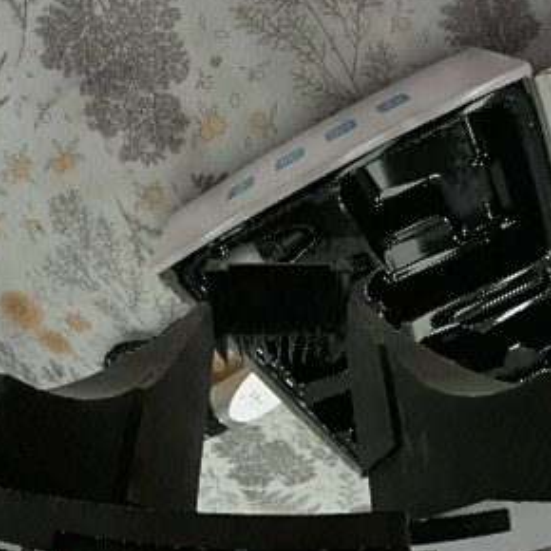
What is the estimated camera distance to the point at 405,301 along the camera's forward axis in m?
0.252

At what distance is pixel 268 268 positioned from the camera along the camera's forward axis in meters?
0.136

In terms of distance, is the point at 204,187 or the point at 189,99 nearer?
the point at 189,99

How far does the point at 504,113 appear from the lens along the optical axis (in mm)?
175

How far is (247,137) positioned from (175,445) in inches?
7.25

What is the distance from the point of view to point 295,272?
13.6 cm

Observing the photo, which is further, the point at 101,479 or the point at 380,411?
the point at 380,411

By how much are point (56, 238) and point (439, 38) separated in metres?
0.273

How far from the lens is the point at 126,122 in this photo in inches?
8.86

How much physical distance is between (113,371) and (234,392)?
0.239m

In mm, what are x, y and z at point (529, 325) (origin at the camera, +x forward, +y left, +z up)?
(272, -188, -33)

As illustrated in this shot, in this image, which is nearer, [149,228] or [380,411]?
[380,411]

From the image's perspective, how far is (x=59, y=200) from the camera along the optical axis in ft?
0.825

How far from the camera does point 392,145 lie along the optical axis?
0.177 meters

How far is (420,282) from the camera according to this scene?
0.254 metres

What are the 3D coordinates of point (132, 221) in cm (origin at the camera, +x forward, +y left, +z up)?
(26.3, 9.3, 3.6)

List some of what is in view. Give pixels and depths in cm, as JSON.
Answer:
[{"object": "black comb attachment", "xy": [238, 312], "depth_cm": 14.2}]
